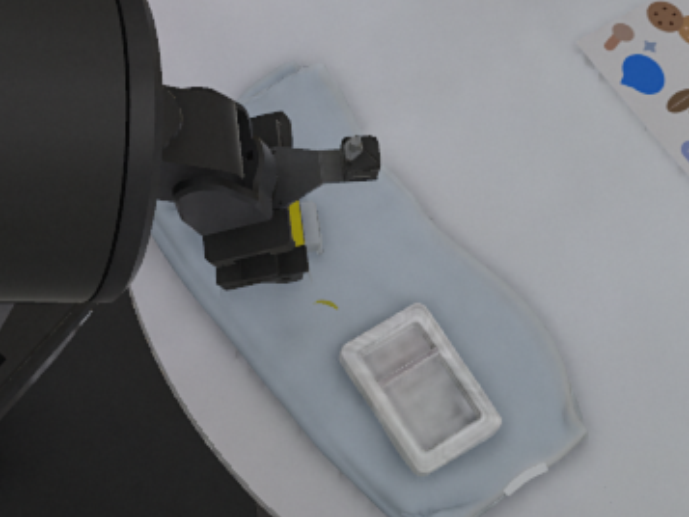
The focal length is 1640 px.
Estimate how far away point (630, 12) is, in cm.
141.3
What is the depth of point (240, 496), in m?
1.643
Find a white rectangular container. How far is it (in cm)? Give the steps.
Location: (439, 394)
Edge pixels: (378, 324), (461, 452)
Size in the image = √((461 - 378)² + (452 - 324)²) = 153 px
Actual size ≈ 11.4 cm
Depth = focal length · actual size / size in the image = 1640 · 11.4 / 153 = 122.2 cm
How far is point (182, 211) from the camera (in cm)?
110.4
